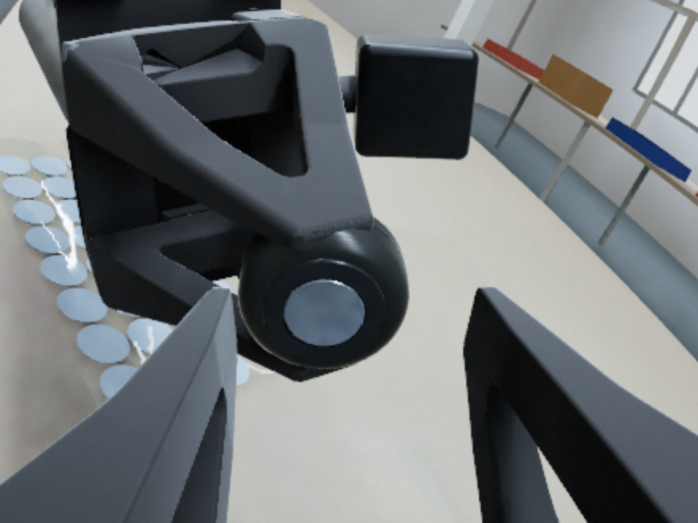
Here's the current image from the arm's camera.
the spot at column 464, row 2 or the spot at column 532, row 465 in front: the spot at column 532, row 465
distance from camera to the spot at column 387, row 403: 35.2 centimetres
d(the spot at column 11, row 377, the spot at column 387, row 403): 20.7 centimetres
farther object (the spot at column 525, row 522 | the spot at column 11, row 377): the spot at column 11, row 377
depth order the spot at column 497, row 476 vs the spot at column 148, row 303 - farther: the spot at column 148, row 303
